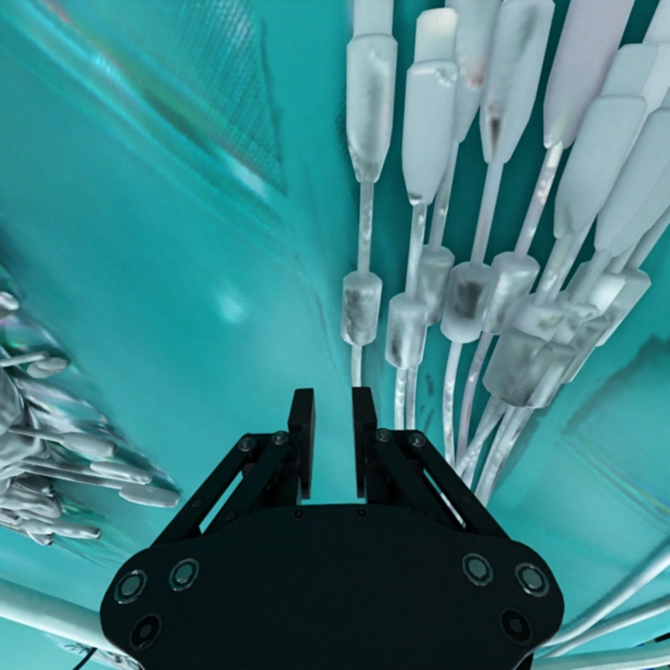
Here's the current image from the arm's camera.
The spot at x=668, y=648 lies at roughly 19.7 cm from the camera.
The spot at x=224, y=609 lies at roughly 6.3 cm from the camera.
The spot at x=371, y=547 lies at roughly 7.2 cm from the camera.
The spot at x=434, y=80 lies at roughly 9.9 cm from the camera.
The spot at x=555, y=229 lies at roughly 11.5 cm from the camera.
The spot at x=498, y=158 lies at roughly 11.0 cm from the camera.
